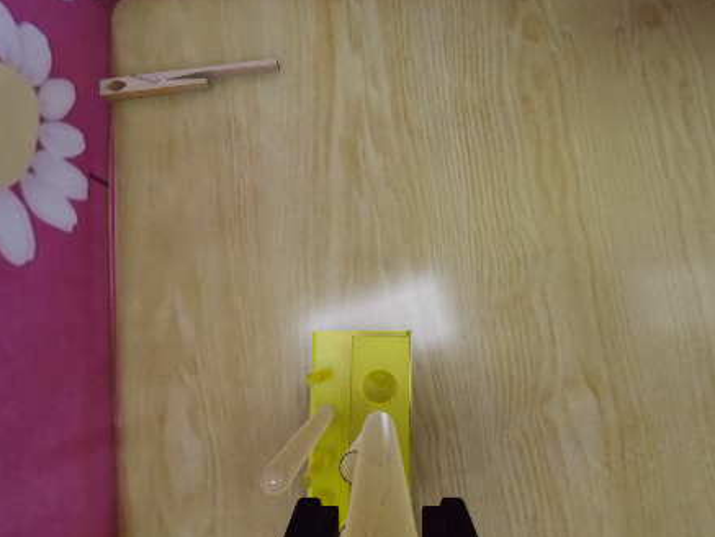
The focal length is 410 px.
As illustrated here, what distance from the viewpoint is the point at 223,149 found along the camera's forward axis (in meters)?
0.395

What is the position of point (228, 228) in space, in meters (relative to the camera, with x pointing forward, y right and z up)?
(0.383, -0.117, 0.036)

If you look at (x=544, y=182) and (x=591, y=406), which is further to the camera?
(x=544, y=182)

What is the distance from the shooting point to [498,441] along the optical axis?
1.124 ft

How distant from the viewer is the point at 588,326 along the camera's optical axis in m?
0.352

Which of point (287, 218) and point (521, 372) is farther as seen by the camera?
point (287, 218)

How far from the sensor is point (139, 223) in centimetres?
38.9

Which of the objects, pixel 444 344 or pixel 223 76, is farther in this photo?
pixel 223 76

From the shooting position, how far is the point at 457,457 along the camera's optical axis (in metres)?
0.343

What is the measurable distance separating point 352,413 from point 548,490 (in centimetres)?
19.7

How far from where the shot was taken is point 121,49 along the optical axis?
416 millimetres

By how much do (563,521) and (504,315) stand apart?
17.4 cm

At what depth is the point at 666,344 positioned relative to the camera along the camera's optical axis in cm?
34.6

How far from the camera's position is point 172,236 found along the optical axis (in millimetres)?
385

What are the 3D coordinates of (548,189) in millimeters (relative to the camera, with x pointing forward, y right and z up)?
(372, 177, 73)

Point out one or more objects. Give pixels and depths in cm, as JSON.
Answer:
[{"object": "wooden clamp", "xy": [198, 82], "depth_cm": 39.2}]

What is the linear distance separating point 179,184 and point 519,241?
31.7cm

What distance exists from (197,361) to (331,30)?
336 mm
